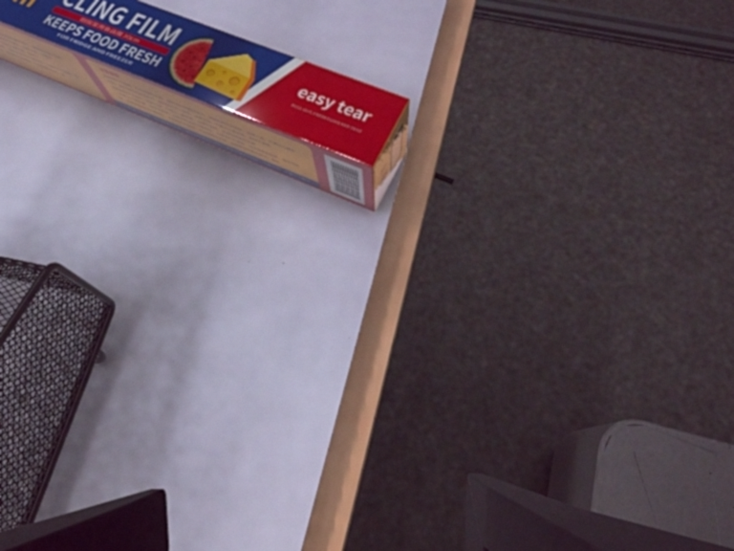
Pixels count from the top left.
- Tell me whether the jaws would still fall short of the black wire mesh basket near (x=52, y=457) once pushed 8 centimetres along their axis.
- yes
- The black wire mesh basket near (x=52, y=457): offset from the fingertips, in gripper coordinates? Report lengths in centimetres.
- left: 15.4 centimetres, down: 7.2 centimetres, forward: 16.4 centimetres
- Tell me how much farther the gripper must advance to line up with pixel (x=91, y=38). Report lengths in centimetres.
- 24.6 centimetres
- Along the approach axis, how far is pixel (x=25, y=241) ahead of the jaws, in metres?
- 0.241 metres
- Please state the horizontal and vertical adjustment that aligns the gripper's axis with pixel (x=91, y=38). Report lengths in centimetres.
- left: 15.9 centimetres, up: 15.7 centimetres
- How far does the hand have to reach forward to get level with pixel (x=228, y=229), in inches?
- 9.5 inches
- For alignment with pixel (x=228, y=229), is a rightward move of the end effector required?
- no
